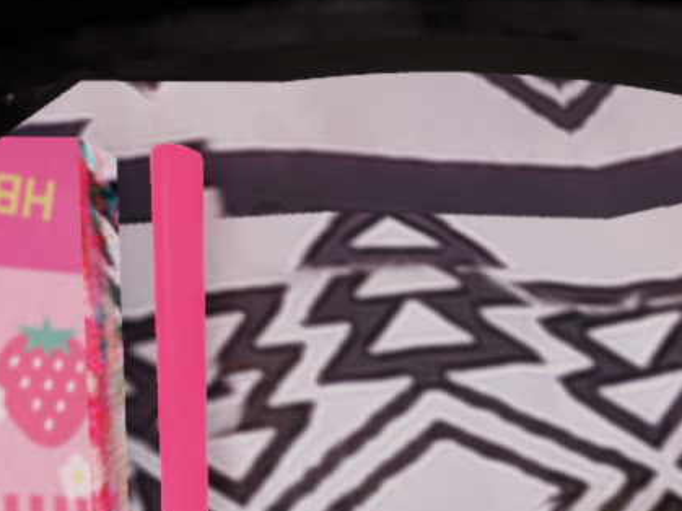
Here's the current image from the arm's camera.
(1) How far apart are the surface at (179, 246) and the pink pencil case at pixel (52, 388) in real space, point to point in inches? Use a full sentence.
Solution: The distance of the surface at (179, 246) from the pink pencil case at pixel (52, 388) is about 2.6 inches.
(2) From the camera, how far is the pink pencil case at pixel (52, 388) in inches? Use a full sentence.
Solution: The pink pencil case at pixel (52, 388) lies at roughly 6.6 inches from the camera.
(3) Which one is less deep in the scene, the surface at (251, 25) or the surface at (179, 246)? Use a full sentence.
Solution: Looking at the surface at (251, 25) and the surface at (179, 246), what sits nearer the lens is the surface at (251, 25).
